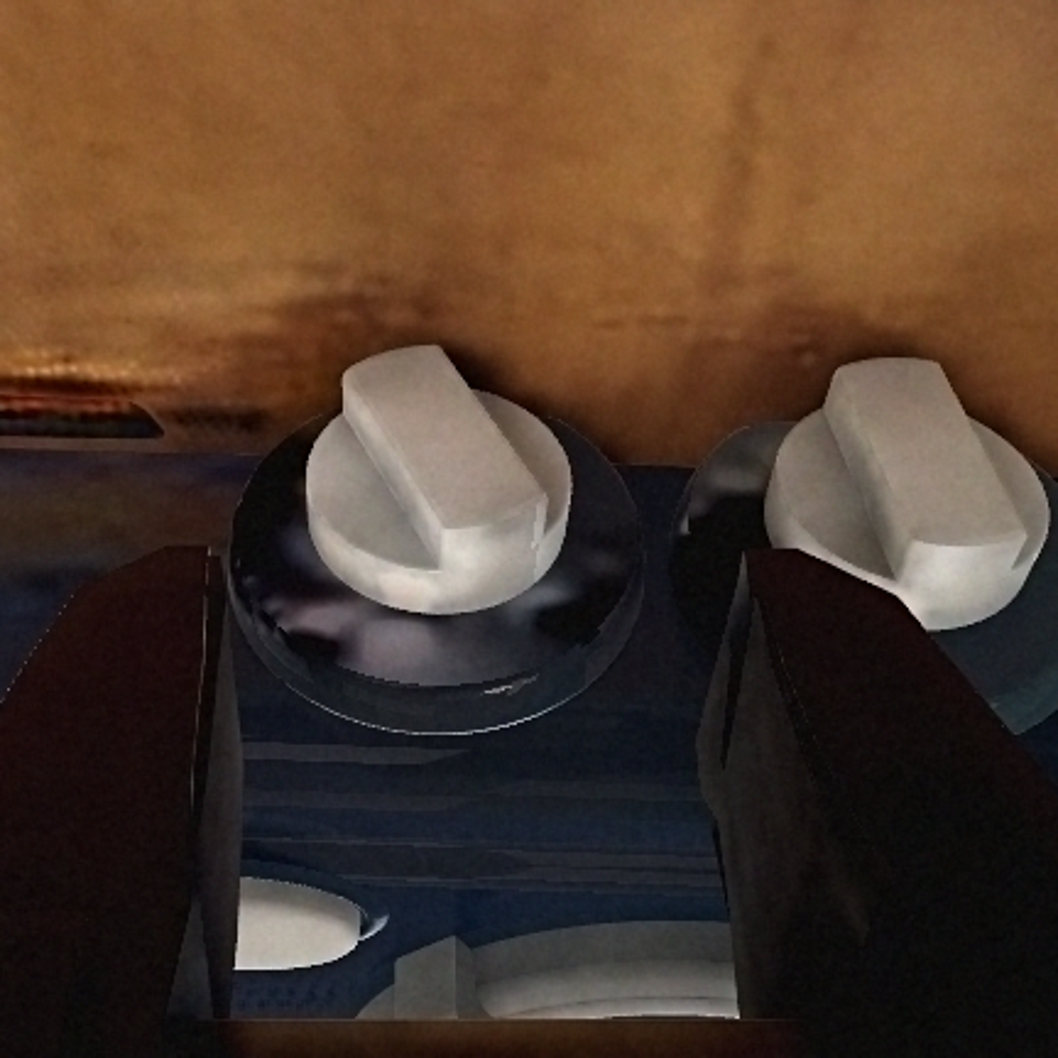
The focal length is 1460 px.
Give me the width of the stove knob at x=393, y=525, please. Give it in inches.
The stove knob at x=393, y=525: about 1.1 in.
